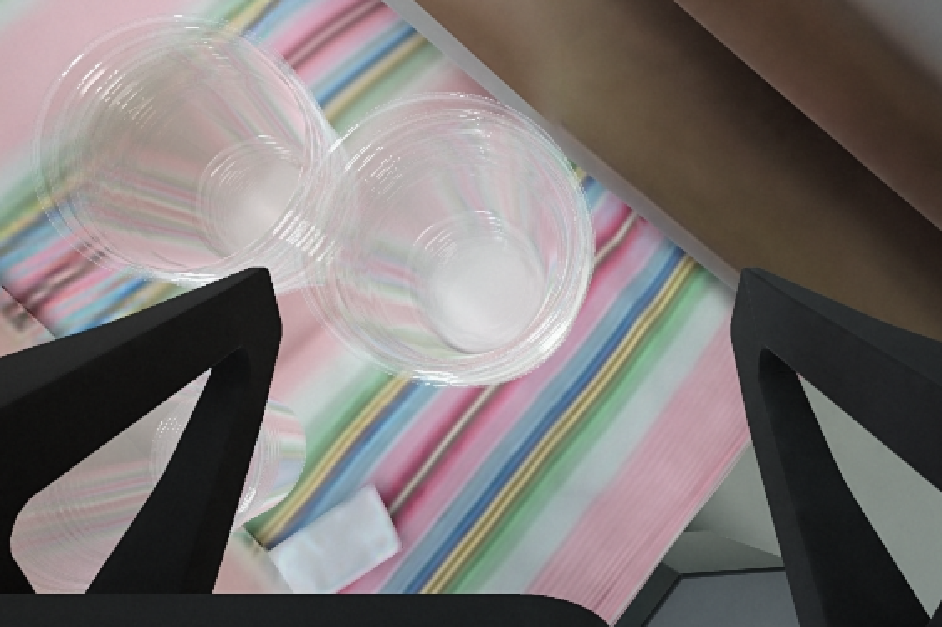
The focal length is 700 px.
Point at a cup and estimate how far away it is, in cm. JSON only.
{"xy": [517, 216], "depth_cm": 22.3}
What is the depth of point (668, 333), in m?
0.308
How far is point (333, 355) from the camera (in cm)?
30.2
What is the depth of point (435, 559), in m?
0.277
